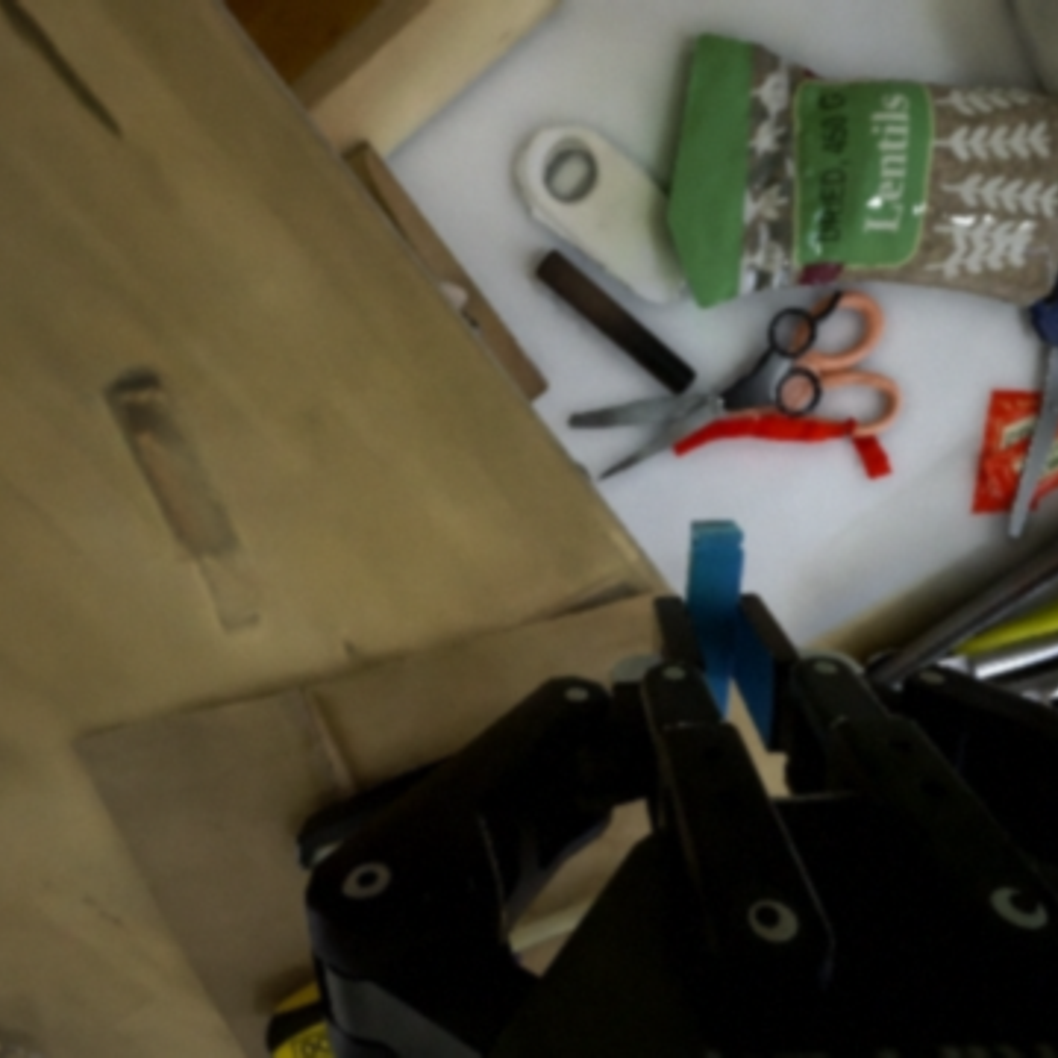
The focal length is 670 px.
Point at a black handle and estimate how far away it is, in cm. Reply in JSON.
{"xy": [553, 268], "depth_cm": 35.7}
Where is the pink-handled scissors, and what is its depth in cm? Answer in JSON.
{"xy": [783, 430], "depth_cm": 39.5}
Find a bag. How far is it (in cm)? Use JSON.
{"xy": [753, 168], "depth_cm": 34.4}
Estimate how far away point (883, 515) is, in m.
0.429
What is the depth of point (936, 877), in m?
0.074
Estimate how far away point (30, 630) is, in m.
0.217
